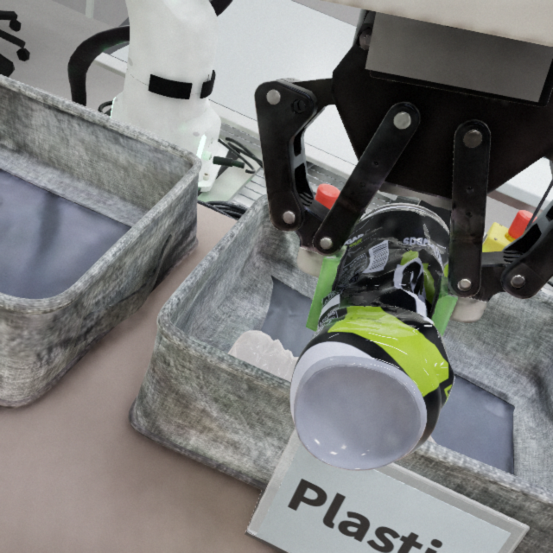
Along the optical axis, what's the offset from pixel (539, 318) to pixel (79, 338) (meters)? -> -0.099
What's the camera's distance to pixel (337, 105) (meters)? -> 0.206
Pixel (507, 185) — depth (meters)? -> 1.065
